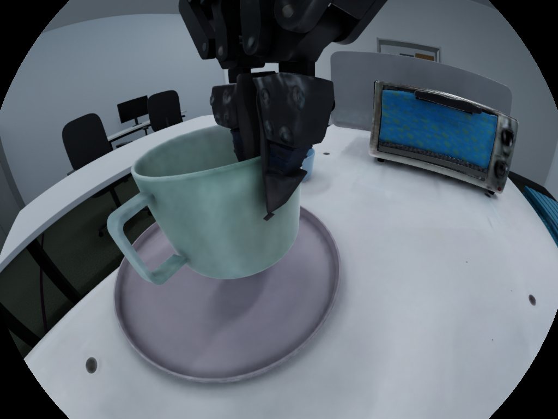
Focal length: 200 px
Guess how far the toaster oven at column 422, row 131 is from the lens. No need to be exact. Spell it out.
thirty-four centimetres
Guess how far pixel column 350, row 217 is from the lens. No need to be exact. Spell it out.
twenty-eight centimetres
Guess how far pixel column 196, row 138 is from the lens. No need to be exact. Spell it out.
eighteen centimetres
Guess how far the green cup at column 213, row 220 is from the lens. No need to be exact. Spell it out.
ten centimetres
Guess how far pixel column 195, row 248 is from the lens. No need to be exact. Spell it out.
eleven centimetres
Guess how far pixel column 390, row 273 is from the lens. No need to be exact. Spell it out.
nineteen centimetres
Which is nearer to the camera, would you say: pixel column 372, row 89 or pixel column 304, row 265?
pixel column 304, row 265
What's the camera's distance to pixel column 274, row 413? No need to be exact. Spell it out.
nine centimetres
